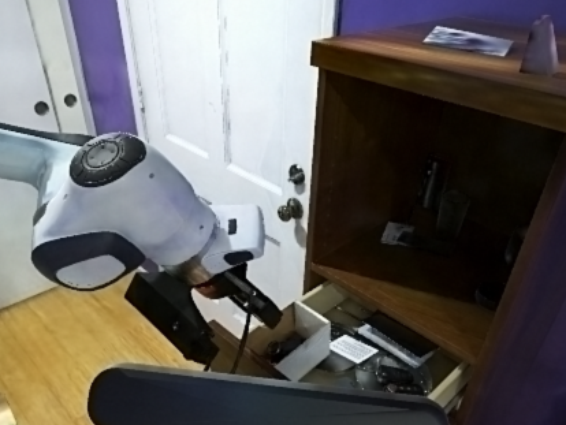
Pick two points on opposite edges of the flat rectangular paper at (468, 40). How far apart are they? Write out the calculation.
Physical size ≈ 11.2 cm
Edges: (429, 35), (511, 47)
Apparent size = √((511 − 429)² + (47 − 35)²) = 83 px
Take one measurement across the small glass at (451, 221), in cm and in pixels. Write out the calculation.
Physical size ≈ 9.6 cm
Edges: (448, 239), (457, 191)
Apparent size = √((457 − 448)² + (239 − 191)²) = 49 px
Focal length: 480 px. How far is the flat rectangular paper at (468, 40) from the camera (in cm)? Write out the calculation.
Distance = focal length × physical size / apparent size = 480 × 11.2 / 83 = 64.8 cm
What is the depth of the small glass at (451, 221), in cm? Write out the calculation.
Distance = focal length × physical size / apparent size = 480 × 9.6 / 49 = 94.0 cm
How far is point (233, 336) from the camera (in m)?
0.737
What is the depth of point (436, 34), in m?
0.678
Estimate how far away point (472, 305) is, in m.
0.801
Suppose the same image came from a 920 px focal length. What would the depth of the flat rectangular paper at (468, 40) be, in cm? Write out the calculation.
Distance = focal length × physical size / apparent size = 920 × 11.2 / 83 = 124.1 cm
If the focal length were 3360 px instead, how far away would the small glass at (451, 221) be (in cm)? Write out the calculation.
Distance = focal length × physical size / apparent size = 3360 × 9.6 / 49 = 658.3 cm
